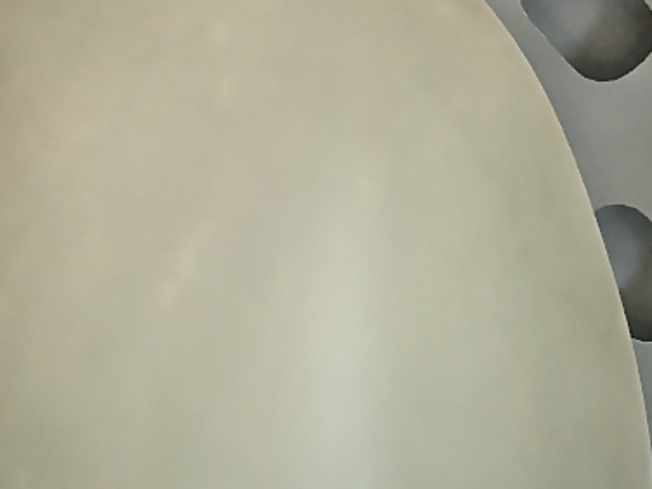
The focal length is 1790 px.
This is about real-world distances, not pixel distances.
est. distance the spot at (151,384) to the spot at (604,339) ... 1.0in.
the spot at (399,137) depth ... 3.4in.
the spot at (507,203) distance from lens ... 3.5in.
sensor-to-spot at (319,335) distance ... 3.3in.
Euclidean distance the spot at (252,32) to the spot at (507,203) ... 0.6in.
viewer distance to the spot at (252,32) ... 3.4in.
